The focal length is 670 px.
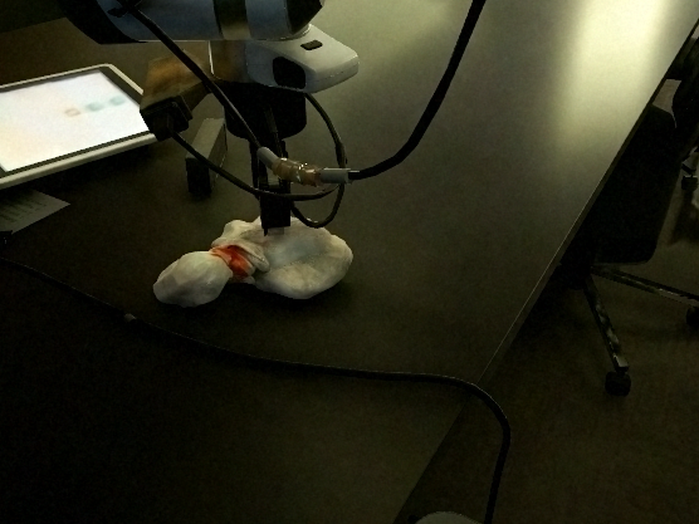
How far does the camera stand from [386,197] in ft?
2.83

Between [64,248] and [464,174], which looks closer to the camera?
[64,248]

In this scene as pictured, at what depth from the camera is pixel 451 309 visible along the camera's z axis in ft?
2.21

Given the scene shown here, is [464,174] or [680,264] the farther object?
[680,264]

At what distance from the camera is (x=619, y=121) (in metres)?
1.10

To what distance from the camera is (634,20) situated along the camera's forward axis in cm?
164.3

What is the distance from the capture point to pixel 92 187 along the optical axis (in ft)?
2.85

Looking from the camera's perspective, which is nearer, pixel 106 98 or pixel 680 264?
pixel 106 98

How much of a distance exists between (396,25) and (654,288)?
965 mm

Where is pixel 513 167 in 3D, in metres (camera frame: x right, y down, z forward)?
(0.234, -0.134, 0.944)

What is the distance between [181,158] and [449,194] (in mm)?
374

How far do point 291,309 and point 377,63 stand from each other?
2.563ft

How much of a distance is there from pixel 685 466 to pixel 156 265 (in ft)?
4.06

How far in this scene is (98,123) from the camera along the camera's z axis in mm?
915

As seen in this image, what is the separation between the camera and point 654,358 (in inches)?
66.94

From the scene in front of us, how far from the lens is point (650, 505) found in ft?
4.40

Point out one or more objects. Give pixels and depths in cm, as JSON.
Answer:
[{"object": "white plush toy", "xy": [311, 267], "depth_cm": 66.3}, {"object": "black cable", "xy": [282, 365], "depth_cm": 58.9}, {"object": "tablet", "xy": [19, 138], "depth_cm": 85.9}]

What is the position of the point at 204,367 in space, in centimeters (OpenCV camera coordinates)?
(-12.8, 9.3, 60.3)
